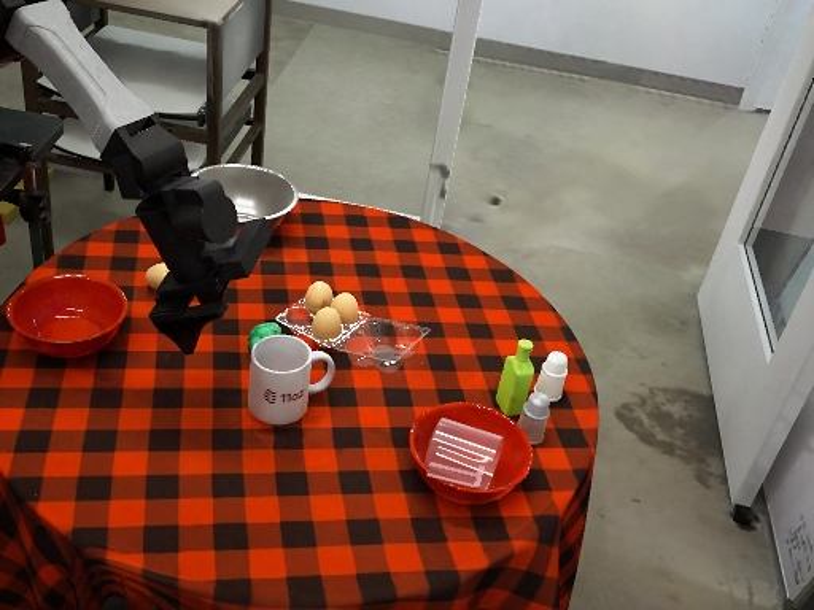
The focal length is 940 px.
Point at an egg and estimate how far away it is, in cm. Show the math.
Location: (323, 328)
Edge pixels: (326, 306), (326, 339)
Size in the image = 339 - 306 = 33 px
True size ≈ 4.9 cm
Depth = focal length * true size / size in the image = 940 * 4.9 / 33 = 139.6 cm
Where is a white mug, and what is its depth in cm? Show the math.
Location: (291, 356)
Edge pixels: (289, 423), (294, 337)
Size in the image = sqrt((294 - 289)^2 + (423 - 337)^2) = 86 px
True size ≈ 11.9 cm
Depth = focal length * true size / size in the image = 940 * 11.9 / 86 = 130.1 cm
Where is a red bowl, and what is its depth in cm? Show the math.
Location: (72, 318)
Edge pixels: (6, 315), (125, 315)
Size in the image = 125 - 6 = 119 px
True size ≈ 16.0 cm
Depth = focal length * true size / size in the image = 940 * 16.0 / 119 = 126.4 cm
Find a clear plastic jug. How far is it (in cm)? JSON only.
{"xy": [461, 455], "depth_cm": 119.9}
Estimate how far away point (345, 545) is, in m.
1.137
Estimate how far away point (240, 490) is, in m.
1.185
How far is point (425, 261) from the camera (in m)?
1.669
